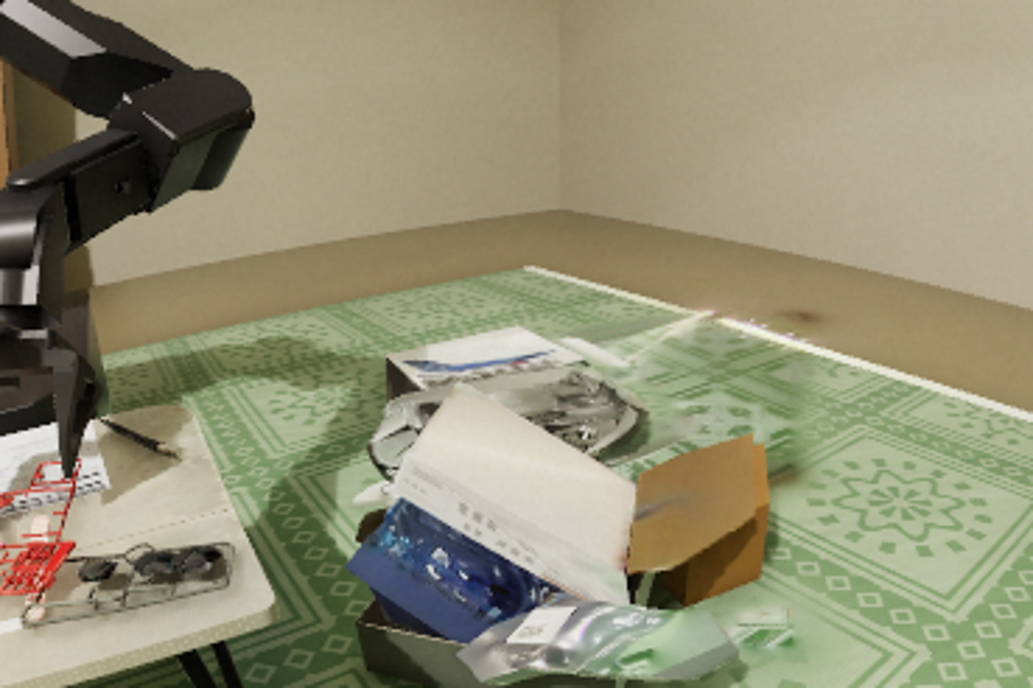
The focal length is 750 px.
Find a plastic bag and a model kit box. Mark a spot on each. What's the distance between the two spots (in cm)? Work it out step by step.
Plastic bag: pixel (634, 636), depth ≈ 56.7 cm
Model kit box: pixel (552, 516), depth ≈ 64.9 cm
Gap in the image plane ≈ 10.7 cm
Depth gap = 64.9 − 56.7 = 8.2 cm
Distance = √(gap in the image plane² + depth gap²) = √(10.7² + 8.2²) = 13.5 cm
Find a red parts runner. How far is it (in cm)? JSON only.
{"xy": [23, 569], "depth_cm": 36.2}
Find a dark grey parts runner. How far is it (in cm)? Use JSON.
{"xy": [146, 563], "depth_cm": 38.1}
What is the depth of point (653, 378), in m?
1.353
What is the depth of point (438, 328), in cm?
164.7
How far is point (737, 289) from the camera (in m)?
1.988
